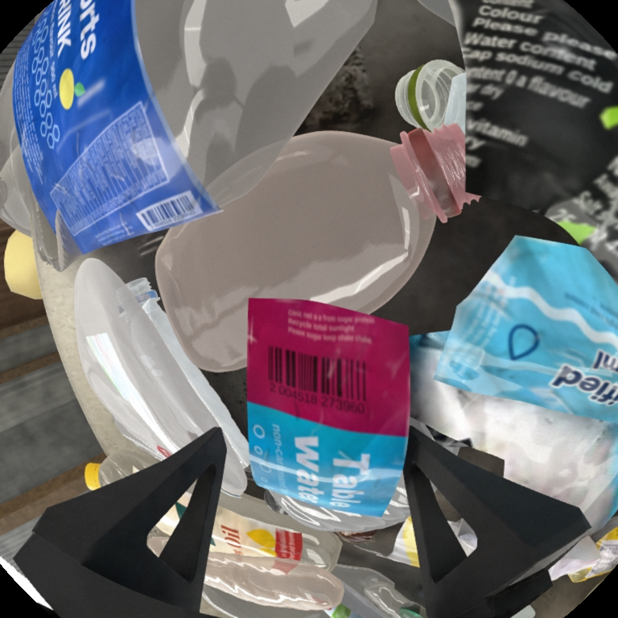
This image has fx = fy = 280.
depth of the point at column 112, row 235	124 mm
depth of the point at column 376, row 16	69 mm
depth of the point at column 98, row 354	156 mm
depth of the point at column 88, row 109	58 mm
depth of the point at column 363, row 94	103 mm
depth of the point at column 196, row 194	89 mm
